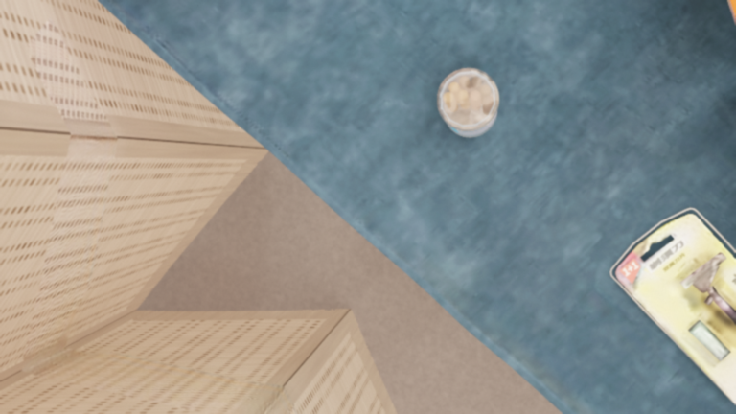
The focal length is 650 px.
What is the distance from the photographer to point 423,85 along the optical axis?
661 millimetres

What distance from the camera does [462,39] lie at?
2.137 ft

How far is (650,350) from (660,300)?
0.05 meters

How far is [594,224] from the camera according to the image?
0.64m

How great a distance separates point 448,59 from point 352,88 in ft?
0.33

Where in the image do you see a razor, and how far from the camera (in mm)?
(705, 270), 609 mm

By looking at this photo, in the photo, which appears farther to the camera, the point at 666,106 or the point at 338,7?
the point at 338,7

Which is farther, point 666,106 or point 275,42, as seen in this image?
point 275,42

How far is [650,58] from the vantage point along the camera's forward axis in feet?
2.04

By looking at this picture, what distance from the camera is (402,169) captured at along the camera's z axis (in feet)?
2.20

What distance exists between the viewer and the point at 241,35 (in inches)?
27.21

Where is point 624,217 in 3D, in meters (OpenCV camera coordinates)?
(0.250, 0.010, 0.635)

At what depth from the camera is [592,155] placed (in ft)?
2.09

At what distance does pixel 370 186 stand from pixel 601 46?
0.26 meters

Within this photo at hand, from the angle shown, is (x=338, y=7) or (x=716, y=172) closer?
(x=716, y=172)

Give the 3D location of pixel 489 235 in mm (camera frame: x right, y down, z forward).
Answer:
(122, 29, 658)

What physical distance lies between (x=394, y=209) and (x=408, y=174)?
3.9 centimetres

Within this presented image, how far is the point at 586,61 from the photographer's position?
24.89 inches
